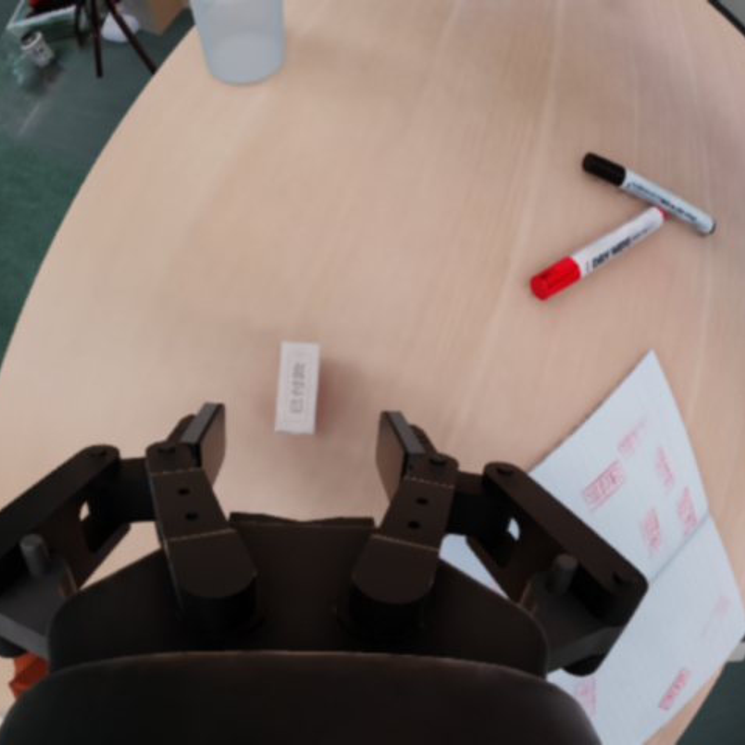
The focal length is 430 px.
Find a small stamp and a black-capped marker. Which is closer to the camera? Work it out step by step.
Small stamp: pixel (286, 419), depth ~ 15.6 cm
Black-capped marker: pixel (665, 196), depth ~ 22.5 cm
Compare the depths: 15.6 < 22.5
Closer: small stamp
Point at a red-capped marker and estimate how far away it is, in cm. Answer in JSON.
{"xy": [641, 228], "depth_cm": 22.1}
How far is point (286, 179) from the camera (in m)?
0.231
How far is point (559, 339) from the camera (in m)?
0.231
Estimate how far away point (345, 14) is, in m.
0.243
